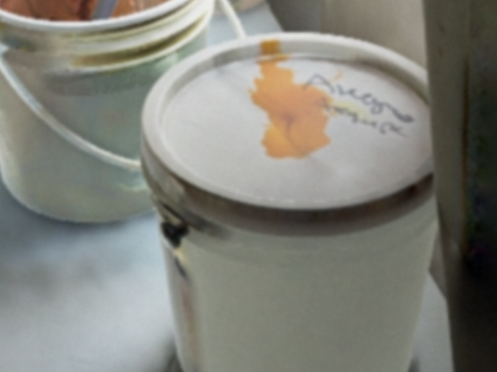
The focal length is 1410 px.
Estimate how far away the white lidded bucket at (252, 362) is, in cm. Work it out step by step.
True size: about 16.3 cm
Edges: (166, 283), (417, 321)
Apparent size = sqrt((417 - 166)^2 + (321 - 283)^2) = 254 px
Distance = focal length * true size / apparent size = 1410 * 16.3 / 254 = 90.5 cm
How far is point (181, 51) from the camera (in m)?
1.05
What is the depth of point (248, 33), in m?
1.34
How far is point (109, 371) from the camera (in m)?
0.97
